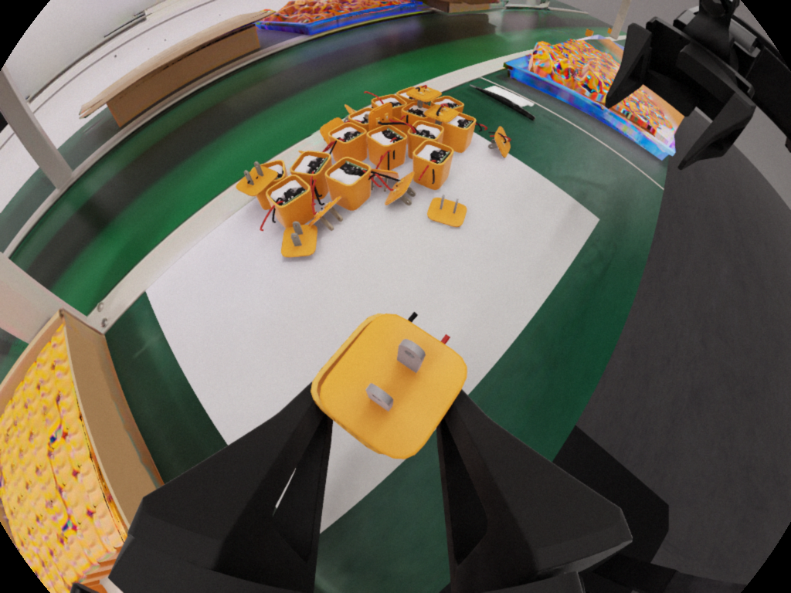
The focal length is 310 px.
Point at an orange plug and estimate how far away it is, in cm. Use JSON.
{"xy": [388, 374], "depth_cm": 8.1}
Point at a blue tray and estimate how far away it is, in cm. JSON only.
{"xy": [643, 140], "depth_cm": 36.6}
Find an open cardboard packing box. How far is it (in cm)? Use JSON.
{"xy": [112, 418], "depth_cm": 15.4}
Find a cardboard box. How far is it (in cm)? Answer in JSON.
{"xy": [137, 95], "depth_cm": 39.1}
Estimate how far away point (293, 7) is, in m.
0.576
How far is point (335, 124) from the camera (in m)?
0.310
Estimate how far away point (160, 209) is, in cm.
30.3
